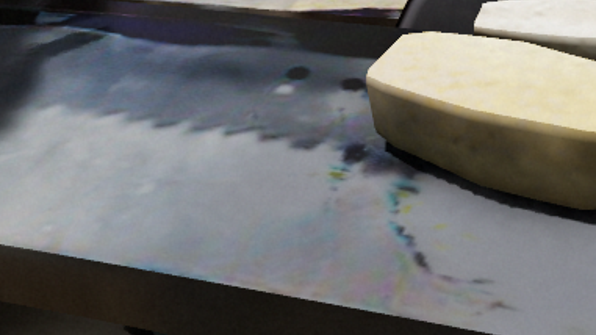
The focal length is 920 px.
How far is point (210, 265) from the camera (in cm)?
24.3
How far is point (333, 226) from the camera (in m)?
0.248
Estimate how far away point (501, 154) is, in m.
0.238
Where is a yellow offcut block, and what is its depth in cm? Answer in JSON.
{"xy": [537, 144], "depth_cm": 23.1}
